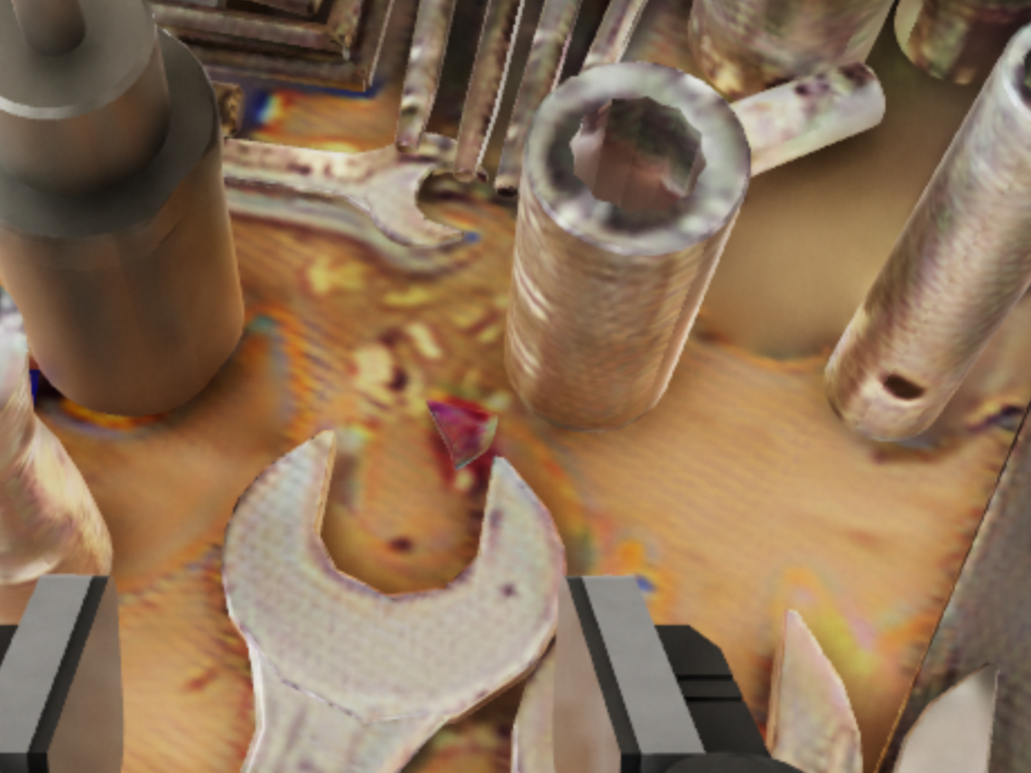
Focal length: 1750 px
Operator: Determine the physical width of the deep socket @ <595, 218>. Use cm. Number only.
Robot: 2.9
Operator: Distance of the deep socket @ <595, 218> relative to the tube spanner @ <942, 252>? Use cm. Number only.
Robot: 4.8
